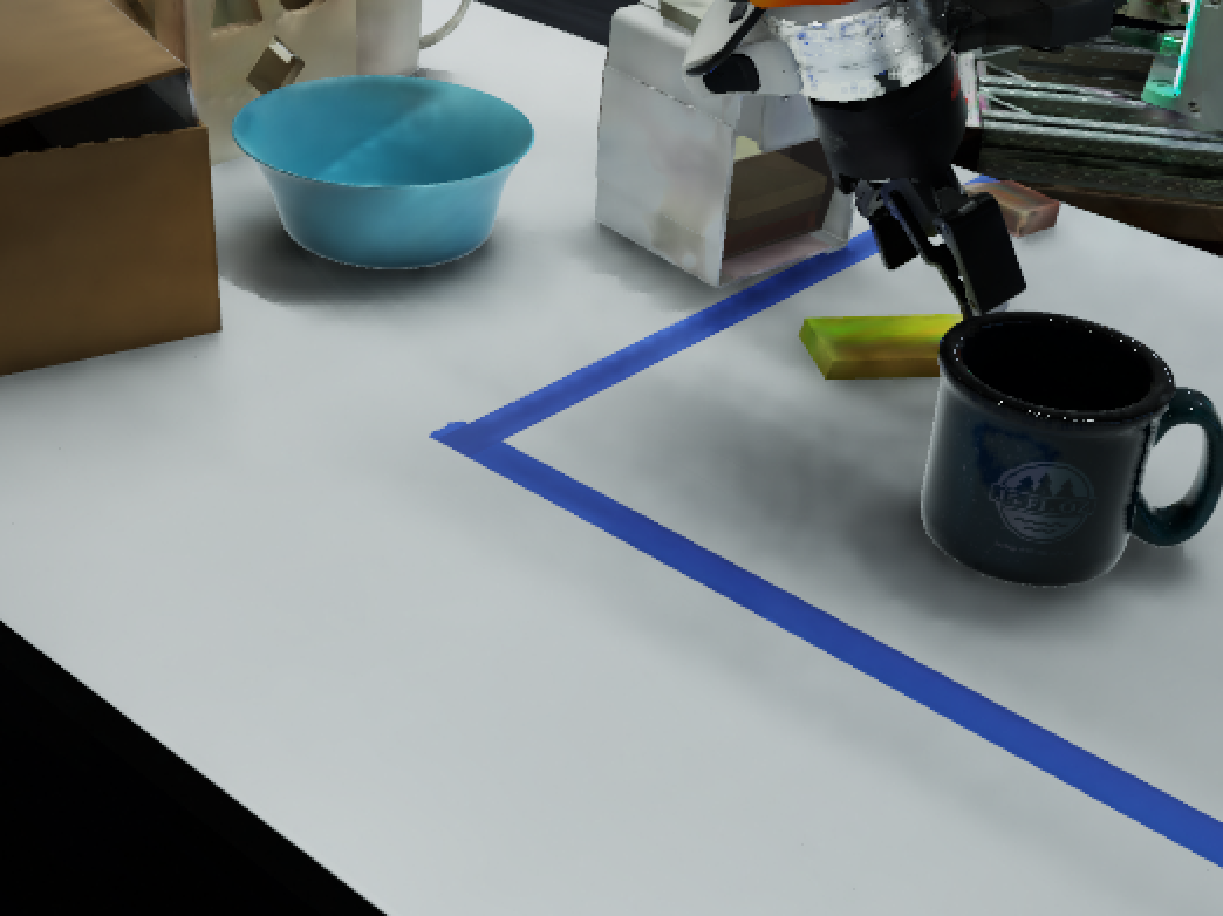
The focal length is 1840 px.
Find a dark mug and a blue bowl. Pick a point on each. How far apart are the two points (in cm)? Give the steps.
Dark mug: pixel (1027, 469), depth ~ 80.5 cm
Blue bowl: pixel (331, 160), depth ~ 117.2 cm
Difference across the image ~ 39.3 cm
Depth difference = 117.2 - 80.5 = 36.7 cm
Total distance = sqrt(difference across the image**2 + depth difference**2) = sqrt(39.3**2 + 36.7**2) = 53.8 cm
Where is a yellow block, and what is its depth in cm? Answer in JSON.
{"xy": [903, 333], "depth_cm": 102.1}
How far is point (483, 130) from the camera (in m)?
1.16
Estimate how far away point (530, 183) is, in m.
1.21
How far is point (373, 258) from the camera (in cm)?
107.6
